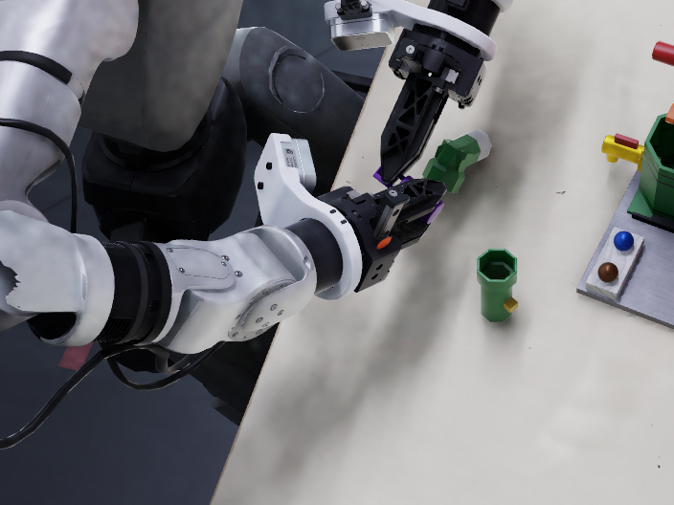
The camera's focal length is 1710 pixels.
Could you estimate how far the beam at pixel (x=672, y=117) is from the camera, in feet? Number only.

3.6

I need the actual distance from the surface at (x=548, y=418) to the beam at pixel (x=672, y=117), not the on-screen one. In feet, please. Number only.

0.8

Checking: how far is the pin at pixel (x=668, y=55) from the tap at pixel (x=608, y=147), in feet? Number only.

0.4

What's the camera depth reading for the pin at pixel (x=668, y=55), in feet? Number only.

3.9

